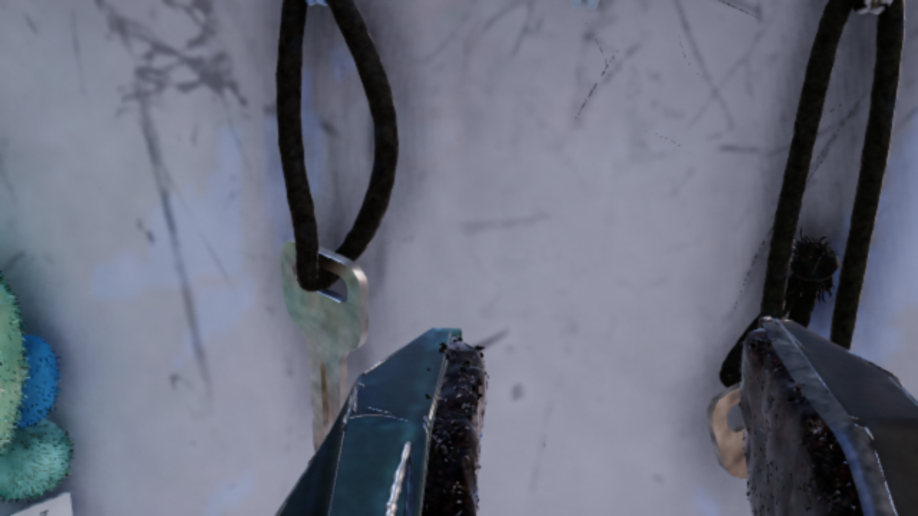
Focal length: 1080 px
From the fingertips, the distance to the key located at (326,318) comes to 8 cm.
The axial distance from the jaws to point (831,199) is 8 cm.
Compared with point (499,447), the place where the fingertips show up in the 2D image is higher.
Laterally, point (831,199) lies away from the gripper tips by 4 cm right.
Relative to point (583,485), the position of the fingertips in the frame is higher.
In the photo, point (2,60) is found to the left of the gripper.
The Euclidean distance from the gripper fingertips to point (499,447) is 11 cm.
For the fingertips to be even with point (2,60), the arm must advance 8 cm.
